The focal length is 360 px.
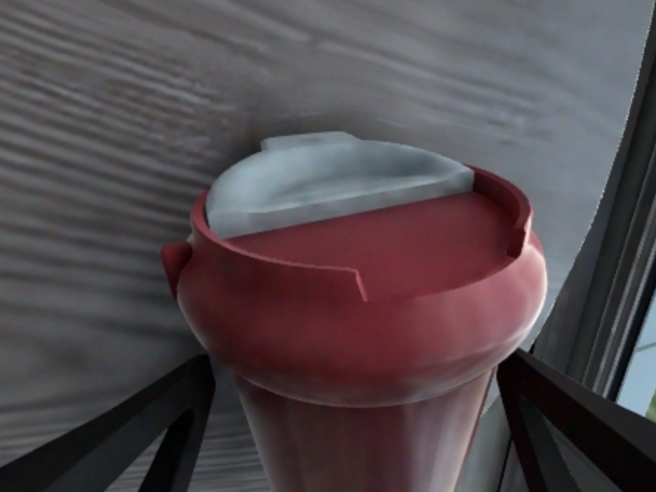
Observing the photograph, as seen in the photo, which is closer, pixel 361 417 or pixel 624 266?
pixel 361 417

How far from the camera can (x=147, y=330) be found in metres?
0.13

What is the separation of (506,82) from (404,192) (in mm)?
85

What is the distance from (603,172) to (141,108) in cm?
19.6

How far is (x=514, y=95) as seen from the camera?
0.14 meters

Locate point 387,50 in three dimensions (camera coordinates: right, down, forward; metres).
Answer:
(0.021, -0.065, 0.122)

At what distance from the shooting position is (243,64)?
11.3cm

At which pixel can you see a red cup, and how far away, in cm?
(393, 356), 5.4 cm

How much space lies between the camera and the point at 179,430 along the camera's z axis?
10.2 centimetres

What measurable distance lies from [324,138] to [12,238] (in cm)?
9.4

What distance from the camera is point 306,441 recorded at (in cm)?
7.6

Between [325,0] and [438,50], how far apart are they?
42mm

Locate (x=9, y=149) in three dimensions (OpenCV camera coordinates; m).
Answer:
(-0.083, -0.025, 0.107)

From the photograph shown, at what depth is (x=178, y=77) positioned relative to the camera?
11.0 centimetres

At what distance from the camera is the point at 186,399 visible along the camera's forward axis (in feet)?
0.33

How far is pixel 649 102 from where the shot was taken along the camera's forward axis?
236 millimetres

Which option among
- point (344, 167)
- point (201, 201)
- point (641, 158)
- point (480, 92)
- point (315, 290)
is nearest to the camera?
point (315, 290)

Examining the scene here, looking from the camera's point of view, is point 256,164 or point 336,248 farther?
point 256,164
